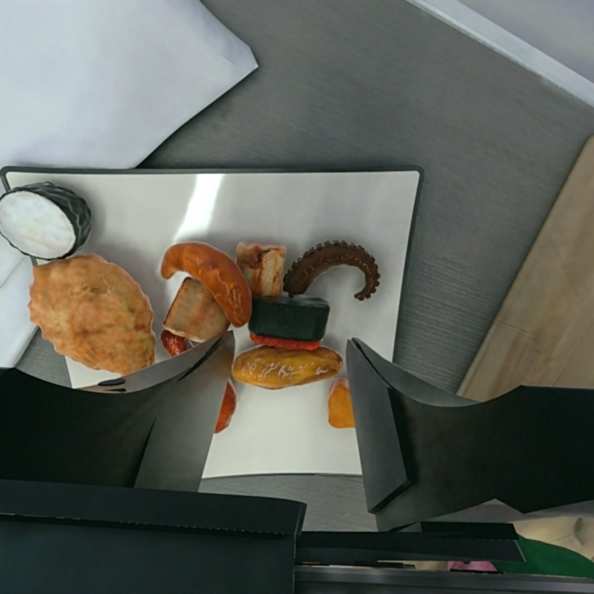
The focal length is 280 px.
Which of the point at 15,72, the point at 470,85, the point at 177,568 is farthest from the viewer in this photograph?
the point at 470,85

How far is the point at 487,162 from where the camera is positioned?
18.1 cm

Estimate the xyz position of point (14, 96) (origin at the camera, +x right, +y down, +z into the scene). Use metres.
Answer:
(-0.138, -0.098, 0.138)

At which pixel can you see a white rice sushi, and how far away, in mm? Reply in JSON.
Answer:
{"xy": [63, 215], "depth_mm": 135}

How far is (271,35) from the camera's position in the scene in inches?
6.06

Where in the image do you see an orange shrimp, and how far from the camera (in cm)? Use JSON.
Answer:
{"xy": [234, 284], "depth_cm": 15.2}

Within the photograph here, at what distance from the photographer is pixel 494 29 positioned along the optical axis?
7.03 inches

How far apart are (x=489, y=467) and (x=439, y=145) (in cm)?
18.8

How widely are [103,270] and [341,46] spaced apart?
0.581 feet

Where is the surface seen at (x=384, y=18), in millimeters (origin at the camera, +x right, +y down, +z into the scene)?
(48, -153, 156)

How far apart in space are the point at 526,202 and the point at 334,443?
216 millimetres

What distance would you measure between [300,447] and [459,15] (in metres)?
0.307

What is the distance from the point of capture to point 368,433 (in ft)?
0.350

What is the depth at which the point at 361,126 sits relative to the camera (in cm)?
17.0

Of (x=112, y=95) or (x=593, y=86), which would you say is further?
(x=593, y=86)

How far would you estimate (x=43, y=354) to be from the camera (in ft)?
0.639

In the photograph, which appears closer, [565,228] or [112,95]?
[112,95]

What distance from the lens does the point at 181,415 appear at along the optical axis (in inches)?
3.48

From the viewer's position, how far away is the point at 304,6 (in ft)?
0.497
